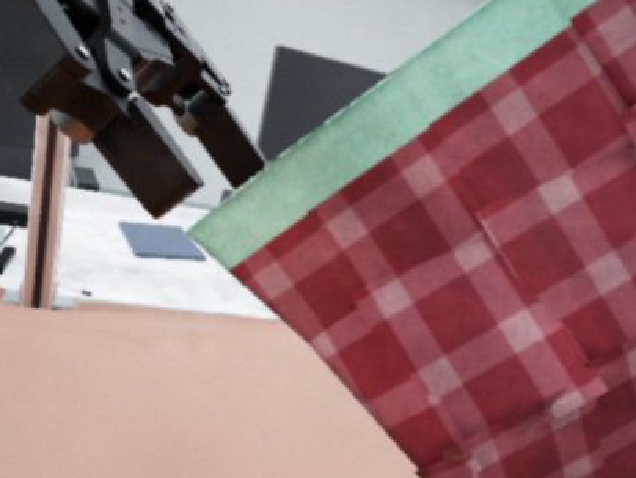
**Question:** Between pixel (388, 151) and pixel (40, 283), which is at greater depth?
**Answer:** Pixel (40, 283), I'd say.

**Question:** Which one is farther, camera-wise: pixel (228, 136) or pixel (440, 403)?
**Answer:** I think pixel (228, 136).

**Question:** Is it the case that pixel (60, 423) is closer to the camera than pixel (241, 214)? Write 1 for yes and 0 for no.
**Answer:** 0

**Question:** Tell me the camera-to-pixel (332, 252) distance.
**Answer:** 24.8 cm from the camera.

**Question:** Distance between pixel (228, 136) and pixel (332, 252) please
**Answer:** They're about 8.8 cm apart.

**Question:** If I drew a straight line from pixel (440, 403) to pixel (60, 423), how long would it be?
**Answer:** That's roughly 47.9 cm.

